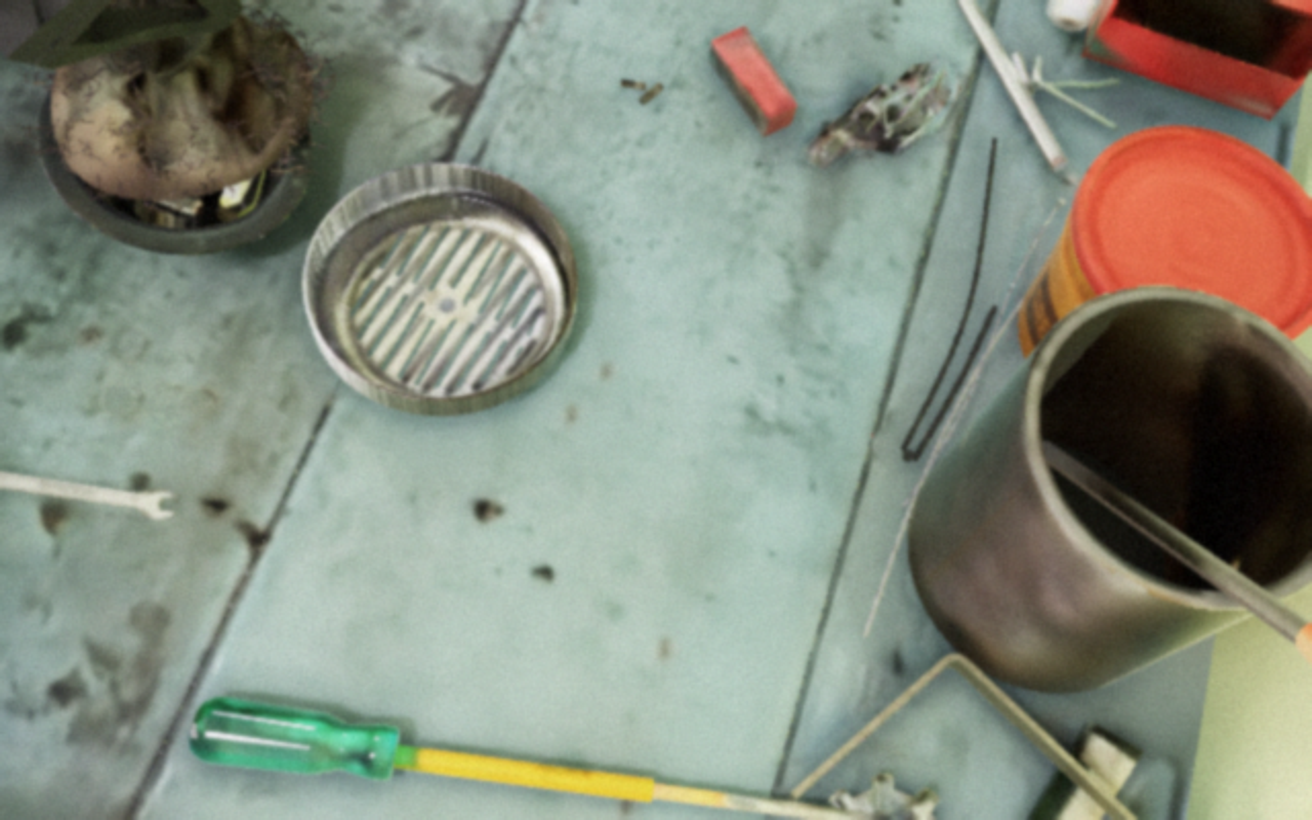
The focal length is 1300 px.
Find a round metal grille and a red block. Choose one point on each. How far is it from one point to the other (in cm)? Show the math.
Round metal grille: at (525, 226), depth ≈ 59.0 cm
Red block: at (777, 113), depth ≈ 62.2 cm
Difference across the image ≈ 13.1 cm
Depth difference = 62.2 − 59.0 = 3.2 cm
Straight-line distance = √(difference across the image² + depth difference²) = √(13.1² + 3.2²) = 13.5 cm
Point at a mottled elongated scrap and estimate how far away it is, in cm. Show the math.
Pixel: (925, 93)
Edges: (867, 94), (901, 152)
Size in pixels = √((901 − 867)² + (152 − 94)²) = 67 px
Physical size ≈ 3.3 cm
Depth = focal length × physical size / size in pixels = 1300 × 3.3 / 67 = 64.0 cm
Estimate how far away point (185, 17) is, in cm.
48.5
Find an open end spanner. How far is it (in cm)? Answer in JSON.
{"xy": [15, 484], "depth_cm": 52.5}
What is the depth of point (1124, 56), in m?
0.67
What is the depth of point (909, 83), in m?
0.65
